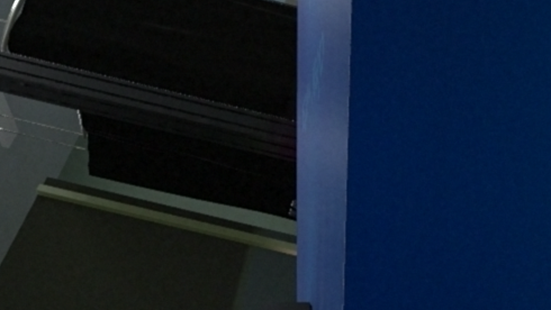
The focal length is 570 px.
### How far into the scene is point (503, 255), counting from the camera? Round it. Tell me briefly.
Point (503, 255) sits about 5 centimetres away.

### From the camera, how far is point (402, 131)? Round it. Tell me briefly.
5 centimetres.

### Could you estimate how far point (340, 130) is from the camera? Round it. Tell me briefly.
Around 6 centimetres.

